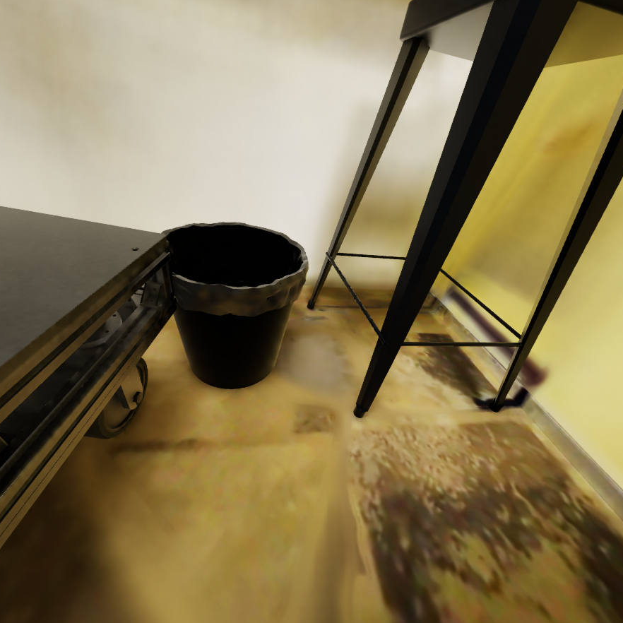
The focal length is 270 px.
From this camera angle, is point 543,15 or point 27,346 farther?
point 543,15

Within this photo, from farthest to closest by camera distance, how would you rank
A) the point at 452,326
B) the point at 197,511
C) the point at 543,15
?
the point at 452,326 → the point at 197,511 → the point at 543,15

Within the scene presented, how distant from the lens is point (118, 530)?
393 millimetres

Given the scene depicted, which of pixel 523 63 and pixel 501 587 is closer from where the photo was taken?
pixel 523 63

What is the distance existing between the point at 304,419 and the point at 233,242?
45.0 centimetres

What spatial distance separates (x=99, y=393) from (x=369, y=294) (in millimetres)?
946

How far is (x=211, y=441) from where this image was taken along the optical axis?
523mm

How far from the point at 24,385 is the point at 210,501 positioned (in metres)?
0.366

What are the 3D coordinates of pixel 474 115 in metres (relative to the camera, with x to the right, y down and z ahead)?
(0.201, -0.247, 0.351)

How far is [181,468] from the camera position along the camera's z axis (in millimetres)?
476

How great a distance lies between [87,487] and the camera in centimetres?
42.3

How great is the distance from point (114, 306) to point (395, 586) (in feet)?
1.835

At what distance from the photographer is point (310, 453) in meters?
0.549

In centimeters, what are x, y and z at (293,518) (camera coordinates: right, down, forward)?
(-3.4, 34.7, 45.7)

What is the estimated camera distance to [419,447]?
61.0 centimetres

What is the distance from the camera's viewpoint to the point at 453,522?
0.507m

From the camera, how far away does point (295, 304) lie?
3.118 ft
